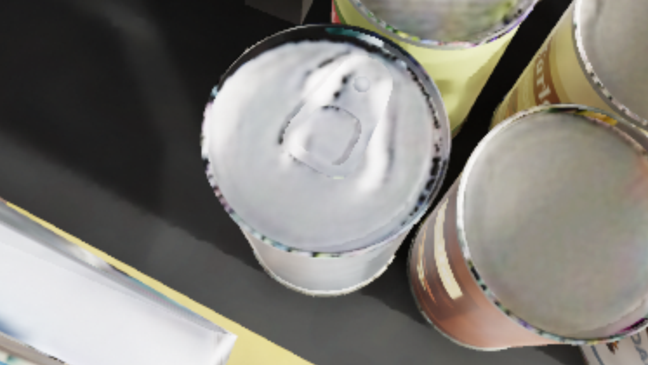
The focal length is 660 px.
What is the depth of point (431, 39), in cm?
15.5
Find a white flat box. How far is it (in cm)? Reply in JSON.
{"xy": [39, 275], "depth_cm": 13.2}
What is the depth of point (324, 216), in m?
0.14
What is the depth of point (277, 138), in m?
0.14
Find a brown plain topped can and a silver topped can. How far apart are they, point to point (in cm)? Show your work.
Brown plain topped can: pixel (560, 193), depth ≈ 14.8 cm
Silver topped can: pixel (357, 127), depth ≈ 14.7 cm
Difference across the image ≈ 4.7 cm
Depth difference = 14.8 - 14.7 = 0.1 cm
Total distance = sqrt(difference across the image^2 + depth difference^2) = sqrt(4.7^2 + 0.1^2) = 4.7 cm
